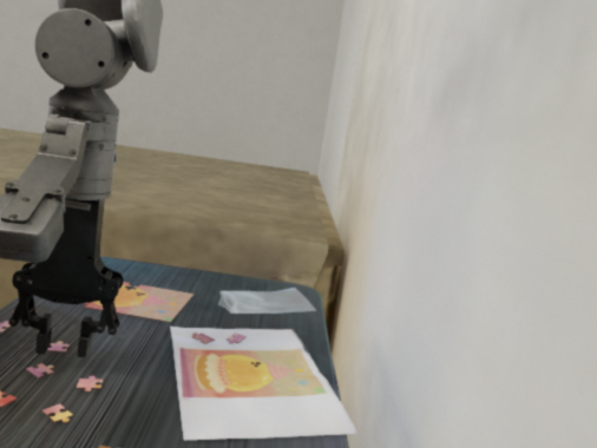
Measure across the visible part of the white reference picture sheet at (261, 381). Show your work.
Actual size ≈ 15.0 cm
Edge pixels: (177, 383), (326, 380)
Size in the image = √((326 − 177)² + (383 − 380)²) = 149 px
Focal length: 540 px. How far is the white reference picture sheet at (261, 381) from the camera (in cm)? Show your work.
Depth = focal length × actual size / size in the image = 540 × 15.0 / 149 = 54.4 cm
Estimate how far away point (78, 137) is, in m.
0.411
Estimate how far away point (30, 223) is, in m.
0.341
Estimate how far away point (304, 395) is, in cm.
52.0
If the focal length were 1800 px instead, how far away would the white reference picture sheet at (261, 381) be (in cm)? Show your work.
Depth = focal length × actual size / size in the image = 1800 × 15.0 / 149 = 181.2 cm
